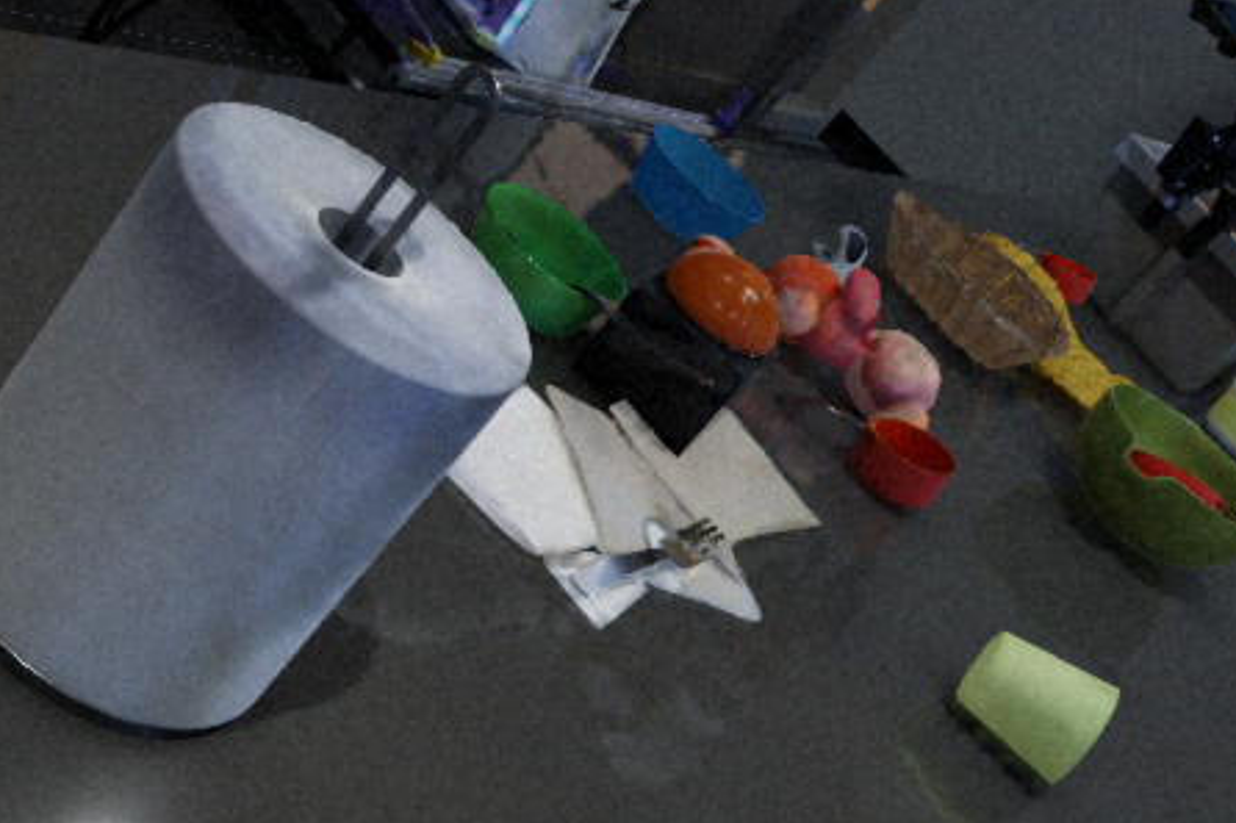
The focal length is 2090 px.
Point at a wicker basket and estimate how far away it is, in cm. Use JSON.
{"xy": [979, 314], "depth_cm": 194.9}
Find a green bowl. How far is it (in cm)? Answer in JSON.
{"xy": [1198, 530], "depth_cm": 178.6}
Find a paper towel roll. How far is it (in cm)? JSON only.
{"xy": [70, 536], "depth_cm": 83.8}
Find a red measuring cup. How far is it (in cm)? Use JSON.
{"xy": [907, 447], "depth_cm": 163.7}
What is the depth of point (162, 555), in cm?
82.9
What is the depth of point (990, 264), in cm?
207.8
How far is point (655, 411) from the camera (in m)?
1.406
